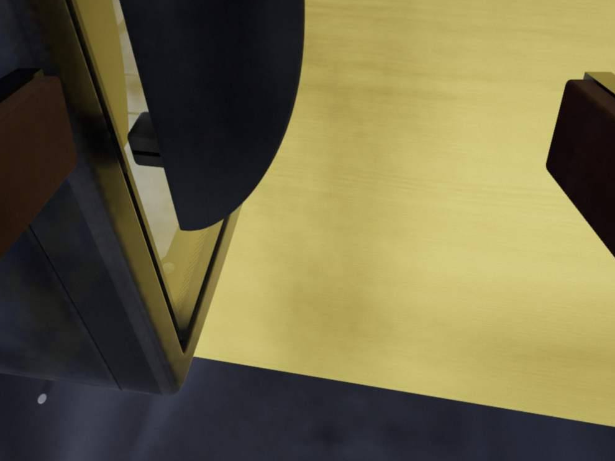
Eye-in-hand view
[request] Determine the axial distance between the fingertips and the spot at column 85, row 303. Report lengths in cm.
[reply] 3.8 cm
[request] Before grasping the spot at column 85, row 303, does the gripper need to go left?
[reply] Yes
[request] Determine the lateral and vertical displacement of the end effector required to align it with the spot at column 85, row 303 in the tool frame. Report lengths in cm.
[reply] Left 6.4 cm, down 7.5 cm
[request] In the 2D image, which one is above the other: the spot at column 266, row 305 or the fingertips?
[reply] The fingertips
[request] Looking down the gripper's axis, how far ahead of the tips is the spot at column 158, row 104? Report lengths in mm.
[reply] 31 mm
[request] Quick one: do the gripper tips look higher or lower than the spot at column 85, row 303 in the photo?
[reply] Higher
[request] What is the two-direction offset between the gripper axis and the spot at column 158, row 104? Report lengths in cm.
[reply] Left 3.3 cm, down 1.0 cm
